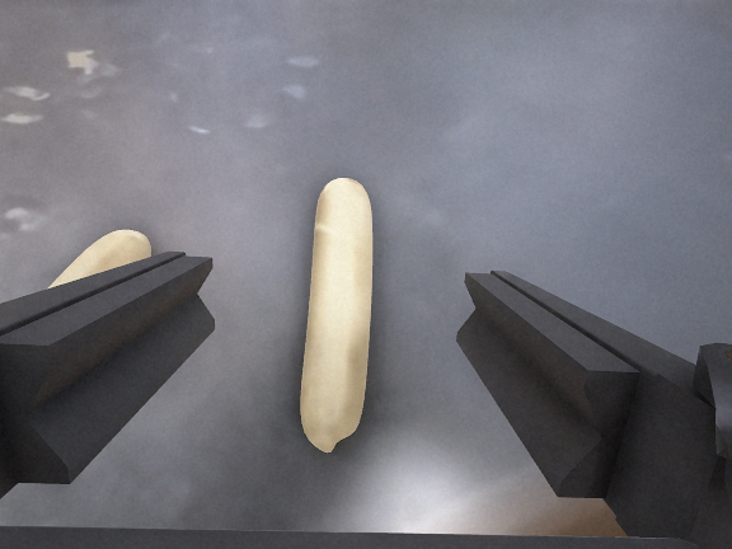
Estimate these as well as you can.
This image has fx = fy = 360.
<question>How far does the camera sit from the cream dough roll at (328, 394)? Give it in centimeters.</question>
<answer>13.1 cm</answer>
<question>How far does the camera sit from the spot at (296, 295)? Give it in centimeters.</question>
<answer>16.6 cm</answer>
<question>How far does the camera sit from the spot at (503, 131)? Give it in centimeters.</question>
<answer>20.9 cm</answer>
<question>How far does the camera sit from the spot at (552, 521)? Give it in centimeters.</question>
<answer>14.2 cm</answer>
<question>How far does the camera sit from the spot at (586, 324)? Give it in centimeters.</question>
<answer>6.4 cm</answer>
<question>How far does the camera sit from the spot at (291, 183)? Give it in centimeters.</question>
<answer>18.7 cm</answer>
